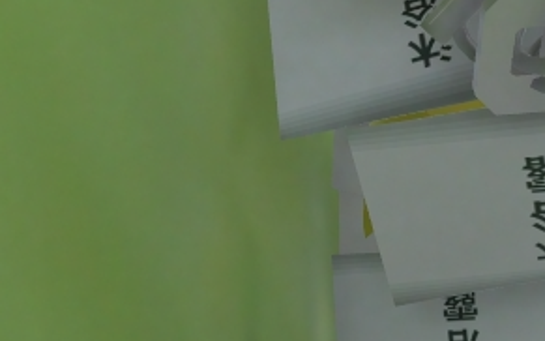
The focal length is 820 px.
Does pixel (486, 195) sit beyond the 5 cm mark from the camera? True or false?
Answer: true
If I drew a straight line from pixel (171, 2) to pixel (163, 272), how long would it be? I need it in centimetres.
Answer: 4.4
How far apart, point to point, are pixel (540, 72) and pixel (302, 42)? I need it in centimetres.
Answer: 4.7
